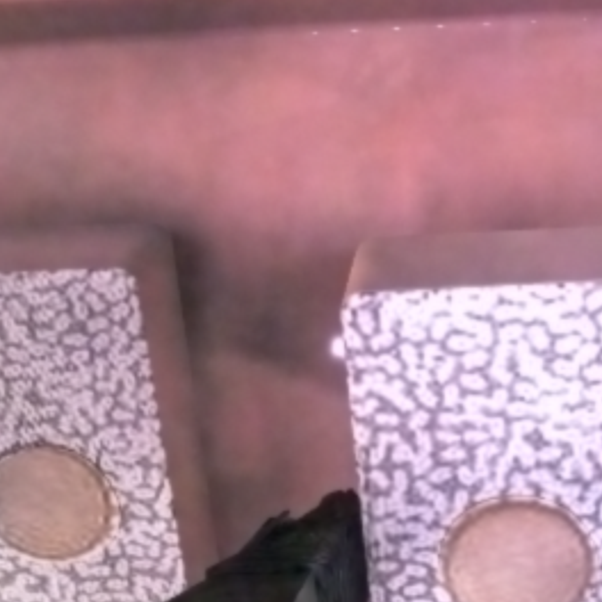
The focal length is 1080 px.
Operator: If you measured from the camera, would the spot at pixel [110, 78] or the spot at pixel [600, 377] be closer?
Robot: spot at pixel [600, 377]
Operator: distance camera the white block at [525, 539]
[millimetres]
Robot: 125
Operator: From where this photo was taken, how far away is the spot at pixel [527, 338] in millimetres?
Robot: 116
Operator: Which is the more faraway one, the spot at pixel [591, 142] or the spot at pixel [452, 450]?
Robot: spot at pixel [591, 142]
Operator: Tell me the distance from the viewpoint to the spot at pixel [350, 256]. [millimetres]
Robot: 163
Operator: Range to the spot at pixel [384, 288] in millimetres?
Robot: 117
